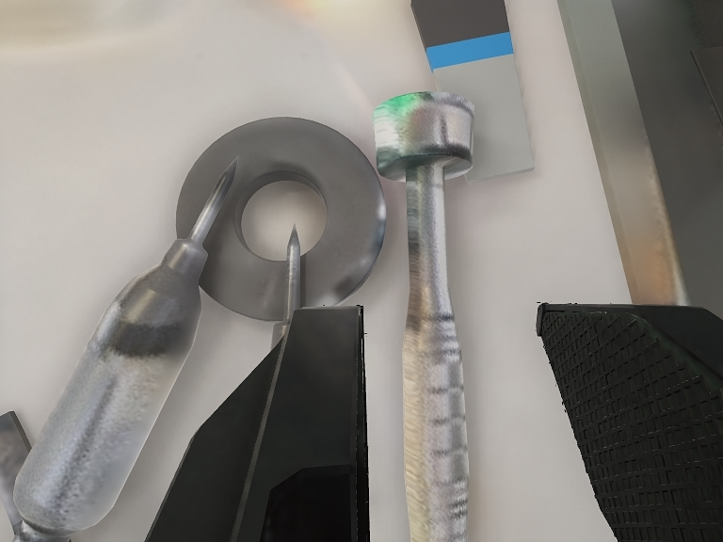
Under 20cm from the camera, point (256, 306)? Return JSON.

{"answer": true}

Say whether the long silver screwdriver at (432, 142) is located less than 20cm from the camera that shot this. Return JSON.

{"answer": true}

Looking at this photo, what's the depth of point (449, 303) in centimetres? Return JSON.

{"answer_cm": 11.2}

